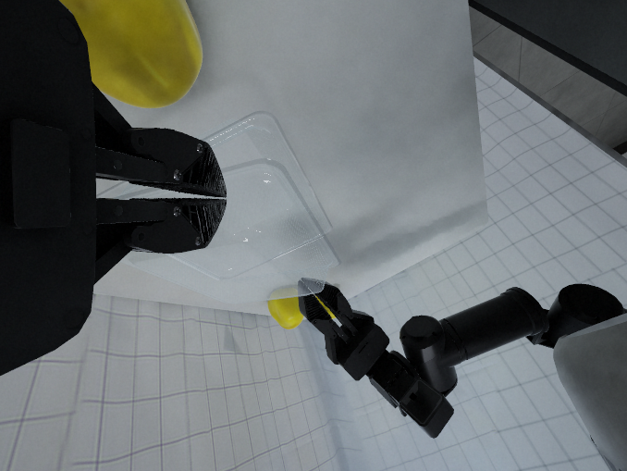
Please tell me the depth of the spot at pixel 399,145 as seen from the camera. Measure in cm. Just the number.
37.2
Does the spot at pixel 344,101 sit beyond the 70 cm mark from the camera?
No.
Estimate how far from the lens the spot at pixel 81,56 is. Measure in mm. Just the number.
64
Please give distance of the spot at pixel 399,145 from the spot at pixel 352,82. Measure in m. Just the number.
0.128
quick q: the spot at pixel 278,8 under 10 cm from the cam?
No.
